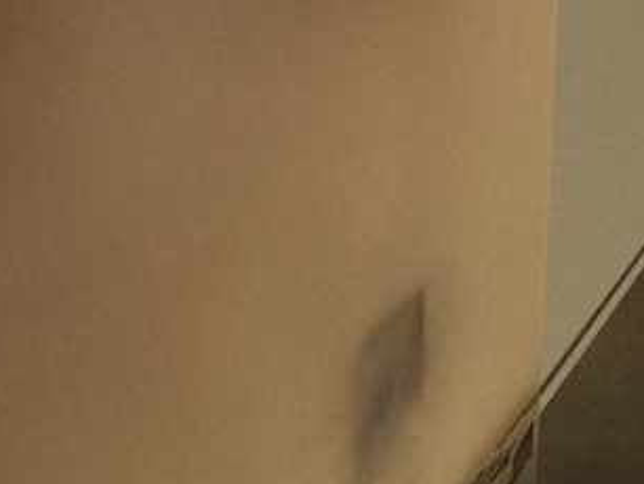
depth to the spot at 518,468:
1.2 m
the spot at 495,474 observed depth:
1.2 m
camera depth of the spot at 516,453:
1.2 m
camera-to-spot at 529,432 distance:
1.2 m
